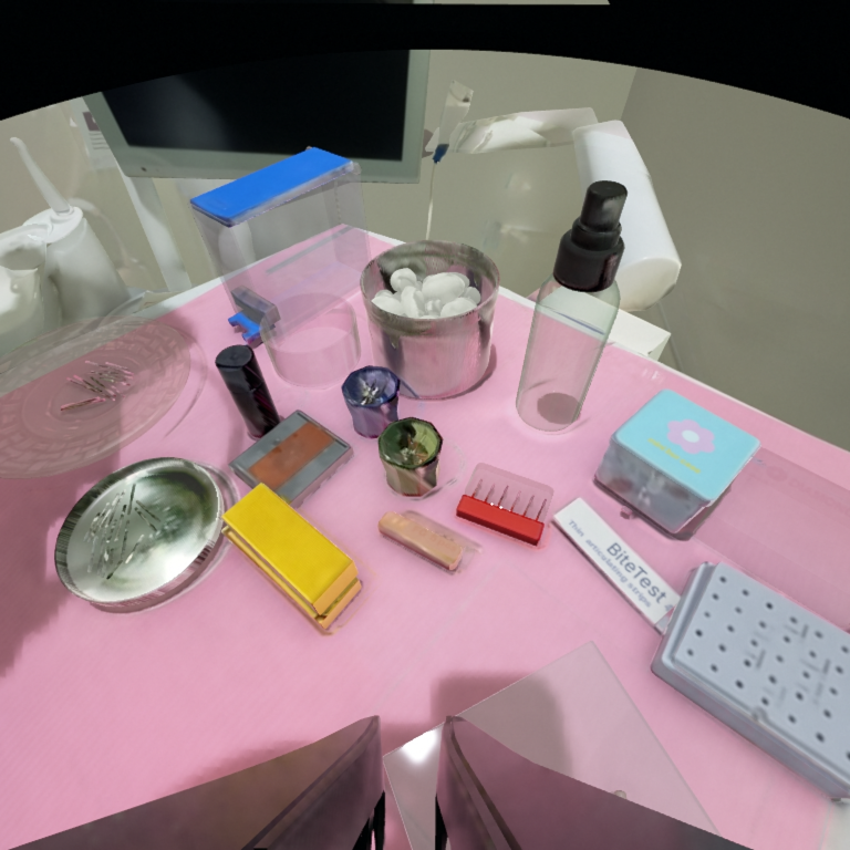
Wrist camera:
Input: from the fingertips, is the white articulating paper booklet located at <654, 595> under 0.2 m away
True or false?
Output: true
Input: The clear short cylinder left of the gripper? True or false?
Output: true
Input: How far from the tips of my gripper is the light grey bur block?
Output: 0.143 m
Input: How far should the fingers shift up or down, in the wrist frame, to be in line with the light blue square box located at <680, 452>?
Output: 0.057 m up
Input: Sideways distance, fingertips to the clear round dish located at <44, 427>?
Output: 0.215 m left
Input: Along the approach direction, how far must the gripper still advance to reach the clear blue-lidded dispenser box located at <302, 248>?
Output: 0.184 m
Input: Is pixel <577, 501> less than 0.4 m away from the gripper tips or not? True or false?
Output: true
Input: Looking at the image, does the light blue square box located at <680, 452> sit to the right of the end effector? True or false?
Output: true
